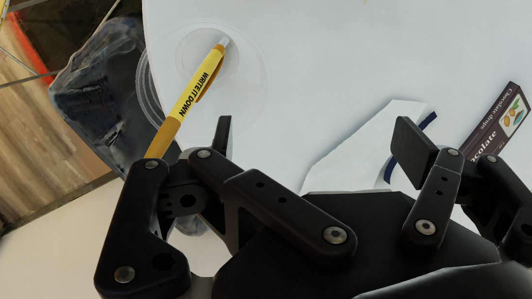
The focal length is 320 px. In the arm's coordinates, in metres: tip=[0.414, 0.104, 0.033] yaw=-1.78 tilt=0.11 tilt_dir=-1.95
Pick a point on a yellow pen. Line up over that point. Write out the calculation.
Yellow pen: pixel (205, 69)
Spot straight below the gripper: (274, 59)
Gap right in the image ≈ -0.059 m
Gap up in the image ≈ 0.005 m (measured parallel to the ground, though from here the point appears below the landing spot)
Image right, in the arm's axes = (cos(yaw), sin(yaw)) = (cos(-1.78), sin(-1.78)) = (-0.208, -0.978)
Image up, in the arm's axes = (-sin(yaw), cos(yaw)) = (0.978, -0.208)
Move = gap right × image right + gap up × image up = -0.059 × (-0.208, -0.978) + 0.005 × (0.978, -0.208) = (0.017, 0.057) m
New position = tip + move = (0.414, 0.104) + (0.017, 0.057) = (0.431, 0.161) m
Distance to move = √(0.017² + 0.057²) = 0.059 m
Already lined up (within 0.02 m)? 0.059 ≥ 0.02, so no
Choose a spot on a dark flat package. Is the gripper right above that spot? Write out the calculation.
Dark flat package: pixel (484, 138)
Spot straight below the gripper: (274, 59)
Gap right in the image ≈ 0.278 m
Gap up in the image ≈ -0.088 m
Image right, in the arm's axes = (cos(yaw), sin(yaw)) = (cos(-1.78), sin(-1.78)) = (-0.208, -0.978)
Image up, in the arm's axes = (-sin(yaw), cos(yaw)) = (0.978, -0.208)
Move = gap right × image right + gap up × image up = 0.278 × (-0.208, -0.978) + (-0.088) × (0.978, -0.208) = (-0.144, -0.254) m
New position = tip + move = (0.414, 0.104) + (-0.144, -0.254) = (0.270, -0.150) m
Distance to move = √((-0.144)² + (-0.254)²) = 0.292 m
Lined up (within 0.02 m)? 0.292 ≥ 0.02, so no
